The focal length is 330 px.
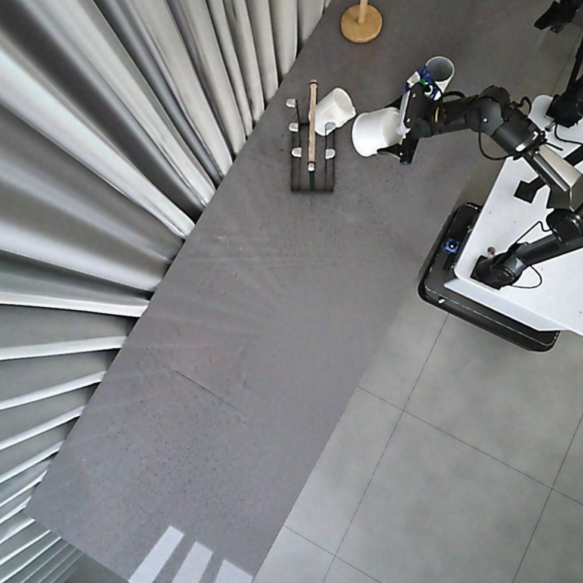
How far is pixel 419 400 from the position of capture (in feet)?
5.558

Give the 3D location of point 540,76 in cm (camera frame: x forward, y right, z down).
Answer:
(189.5, 144.8, -125.0)

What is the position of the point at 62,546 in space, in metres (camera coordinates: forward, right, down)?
(1.339, -0.941, 1.050)

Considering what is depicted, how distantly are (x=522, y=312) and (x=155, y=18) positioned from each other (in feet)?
5.306

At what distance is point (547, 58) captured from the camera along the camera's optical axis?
190.8 cm

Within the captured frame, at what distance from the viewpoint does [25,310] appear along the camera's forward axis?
72.5cm

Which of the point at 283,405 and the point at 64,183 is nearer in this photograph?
the point at 64,183

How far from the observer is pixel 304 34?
1.072m

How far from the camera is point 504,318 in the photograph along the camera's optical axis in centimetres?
157.9

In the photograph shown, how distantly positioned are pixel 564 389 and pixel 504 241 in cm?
117.2

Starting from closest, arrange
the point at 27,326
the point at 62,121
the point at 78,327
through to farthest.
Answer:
the point at 62,121 < the point at 27,326 < the point at 78,327

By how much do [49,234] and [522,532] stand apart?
224.9 cm

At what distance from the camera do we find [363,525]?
1630 mm

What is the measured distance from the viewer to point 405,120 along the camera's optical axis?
2.034ft

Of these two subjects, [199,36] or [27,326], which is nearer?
[199,36]

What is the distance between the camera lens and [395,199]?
0.984 meters

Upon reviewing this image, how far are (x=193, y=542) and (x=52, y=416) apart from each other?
509 millimetres
